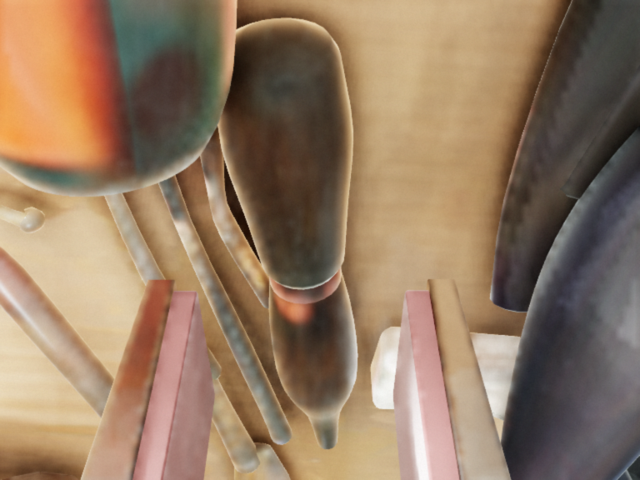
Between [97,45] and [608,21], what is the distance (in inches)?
2.52

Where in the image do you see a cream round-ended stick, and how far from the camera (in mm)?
(20, 218), 120 mm

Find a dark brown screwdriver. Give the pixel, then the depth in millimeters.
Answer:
(289, 176), 96 millimeters

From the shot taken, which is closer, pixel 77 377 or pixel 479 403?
pixel 479 403

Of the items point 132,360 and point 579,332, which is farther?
point 579,332

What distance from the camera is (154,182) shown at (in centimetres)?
8.0

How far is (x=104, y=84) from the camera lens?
67 mm

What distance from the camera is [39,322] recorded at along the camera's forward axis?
0.10 m

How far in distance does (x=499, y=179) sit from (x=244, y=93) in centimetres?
5.3

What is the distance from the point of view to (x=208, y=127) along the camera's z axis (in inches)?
3.18

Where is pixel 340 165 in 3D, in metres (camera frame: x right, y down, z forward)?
(0.003, -0.011, 0.099)

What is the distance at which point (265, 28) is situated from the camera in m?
0.09

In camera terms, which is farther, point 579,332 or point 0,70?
point 579,332

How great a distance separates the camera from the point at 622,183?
9.6cm

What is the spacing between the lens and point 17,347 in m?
0.15

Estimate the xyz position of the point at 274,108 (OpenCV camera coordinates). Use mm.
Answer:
(-6, -17, 89)

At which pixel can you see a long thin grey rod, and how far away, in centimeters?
(280, 425), 16.1 centimeters

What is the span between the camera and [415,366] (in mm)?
81
